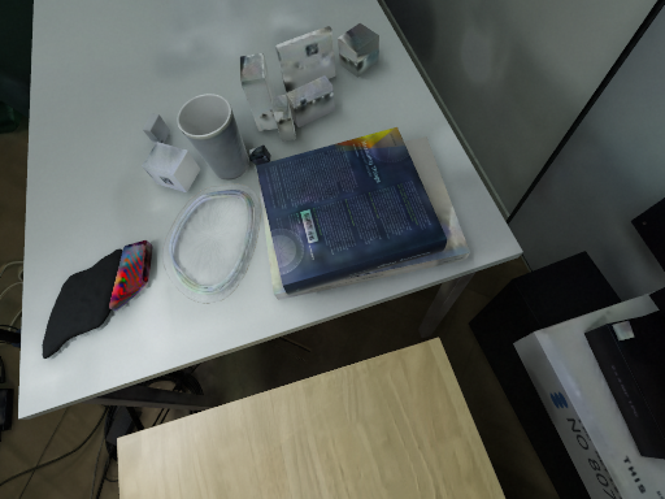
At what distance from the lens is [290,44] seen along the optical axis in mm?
685

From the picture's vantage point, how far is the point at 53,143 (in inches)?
30.71

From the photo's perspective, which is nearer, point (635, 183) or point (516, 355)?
point (635, 183)

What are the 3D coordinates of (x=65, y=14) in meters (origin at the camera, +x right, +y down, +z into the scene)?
(-0.661, -0.580, 0.952)

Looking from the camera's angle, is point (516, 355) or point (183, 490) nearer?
point (183, 490)

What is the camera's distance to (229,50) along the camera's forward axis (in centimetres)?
84.7

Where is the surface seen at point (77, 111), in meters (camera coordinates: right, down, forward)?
(-0.539, -0.292, 0.812)

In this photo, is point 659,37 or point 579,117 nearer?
point 659,37

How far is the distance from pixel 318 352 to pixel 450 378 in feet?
2.469

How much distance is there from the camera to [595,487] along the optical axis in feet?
2.198

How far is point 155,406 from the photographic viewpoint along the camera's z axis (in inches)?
34.72

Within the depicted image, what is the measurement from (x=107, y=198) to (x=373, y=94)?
54.2 centimetres

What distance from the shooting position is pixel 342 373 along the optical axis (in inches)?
23.08

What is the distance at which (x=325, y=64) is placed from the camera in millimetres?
748

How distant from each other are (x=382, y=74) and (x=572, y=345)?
24.70 inches

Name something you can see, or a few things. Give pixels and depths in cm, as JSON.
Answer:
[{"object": "tall rectangular block", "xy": [260, 86], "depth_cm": 64.7}, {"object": "small silvery cube", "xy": [352, 53], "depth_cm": 73.7}, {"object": "colourful rectangular block", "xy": [125, 268], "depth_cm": 62.1}, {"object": "dark blue book", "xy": [360, 203], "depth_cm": 57.3}]

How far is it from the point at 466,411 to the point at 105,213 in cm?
68.8

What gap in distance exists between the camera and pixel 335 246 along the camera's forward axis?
1.799 feet
